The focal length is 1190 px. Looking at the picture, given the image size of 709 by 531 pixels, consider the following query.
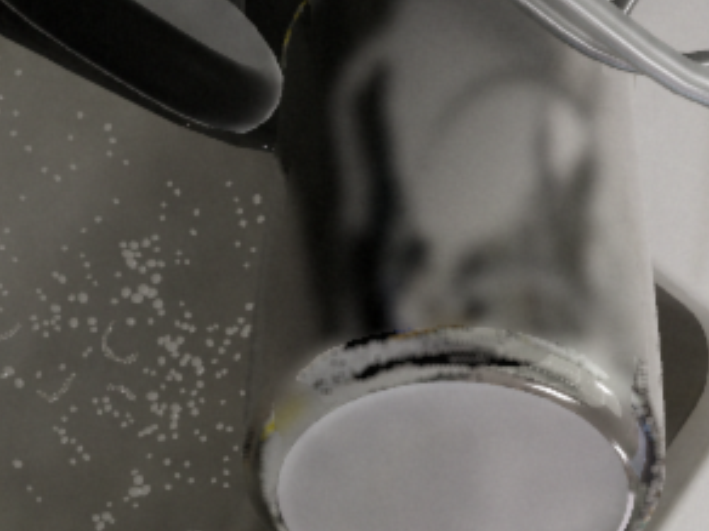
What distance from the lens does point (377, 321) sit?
0.14 metres

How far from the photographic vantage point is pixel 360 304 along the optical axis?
14.3cm

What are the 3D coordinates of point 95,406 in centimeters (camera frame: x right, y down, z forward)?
(-10.6, 5.8, 49.8)

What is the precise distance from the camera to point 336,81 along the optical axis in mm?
183

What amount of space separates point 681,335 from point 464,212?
0.667 ft

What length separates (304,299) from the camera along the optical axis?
150 mm

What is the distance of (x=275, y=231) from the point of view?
0.17m

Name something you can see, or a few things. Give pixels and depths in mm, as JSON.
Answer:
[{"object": "steel cup", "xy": [491, 427], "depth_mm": 142}]

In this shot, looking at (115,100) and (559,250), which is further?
(115,100)

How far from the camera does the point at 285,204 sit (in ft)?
0.56

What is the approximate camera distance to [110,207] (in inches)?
19.13

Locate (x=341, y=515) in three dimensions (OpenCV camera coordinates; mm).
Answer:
(-2, 33, 155)

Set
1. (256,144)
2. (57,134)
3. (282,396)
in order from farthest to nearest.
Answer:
(57,134) → (256,144) → (282,396)

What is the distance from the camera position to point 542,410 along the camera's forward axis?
0.14m

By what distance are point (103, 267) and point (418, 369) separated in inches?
14.55

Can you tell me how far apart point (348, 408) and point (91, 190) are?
0.36m

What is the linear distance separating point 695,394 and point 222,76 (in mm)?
241

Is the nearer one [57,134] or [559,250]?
[559,250]
